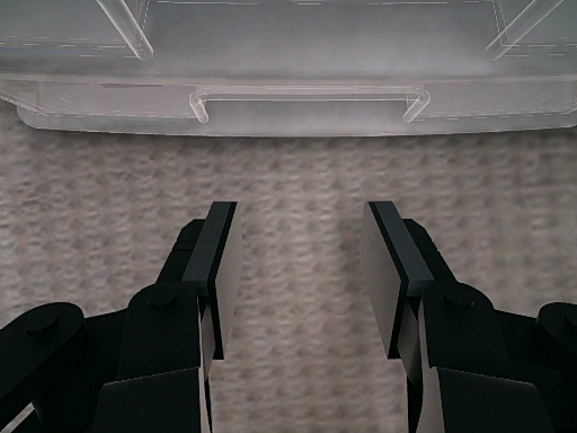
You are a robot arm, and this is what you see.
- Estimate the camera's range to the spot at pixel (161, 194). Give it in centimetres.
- 15.6 cm
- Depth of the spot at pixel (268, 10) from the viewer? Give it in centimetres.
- 8.7 cm
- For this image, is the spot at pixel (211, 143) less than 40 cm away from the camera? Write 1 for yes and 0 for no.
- 1
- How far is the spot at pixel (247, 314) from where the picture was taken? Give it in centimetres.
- 15.6 cm
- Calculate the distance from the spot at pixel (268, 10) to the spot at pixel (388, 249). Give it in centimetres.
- 5.8 cm
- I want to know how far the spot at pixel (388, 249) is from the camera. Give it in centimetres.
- 8.7 cm
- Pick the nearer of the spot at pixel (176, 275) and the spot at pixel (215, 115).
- The spot at pixel (176, 275)
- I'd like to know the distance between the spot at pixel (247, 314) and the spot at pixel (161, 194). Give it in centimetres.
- 5.7 cm
